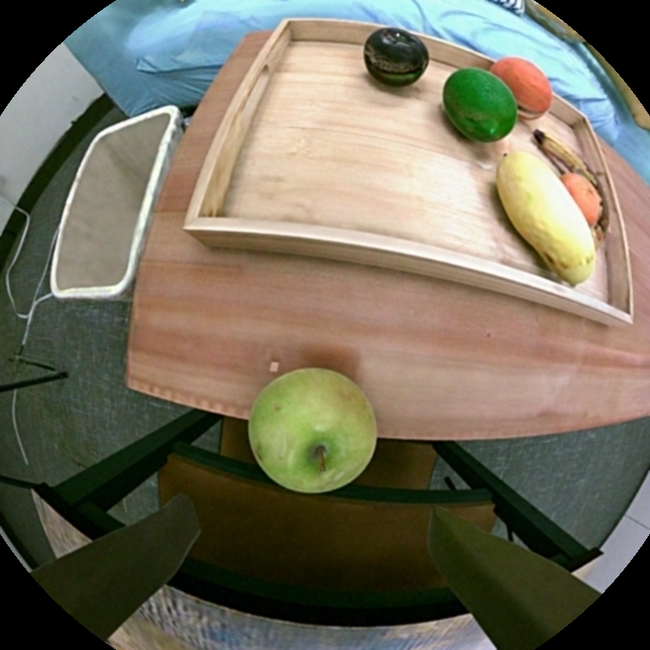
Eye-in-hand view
the black plum at (392,49) z-depth (mm) = 129
larger camera distance the green apple at (305,448) or the green lime at (463,97) = green lime
straight-line distance the yellow mango at (546,194) to the green lime at (463,97) (mm) = 98
farther from viewpoint the surface at (112,318) vs the surface at (350,181) = surface at (112,318)
depth to the yellow mango at (546,194) (mm) = 123
the surface at (516,446) depth (from camera) (mm) = 647
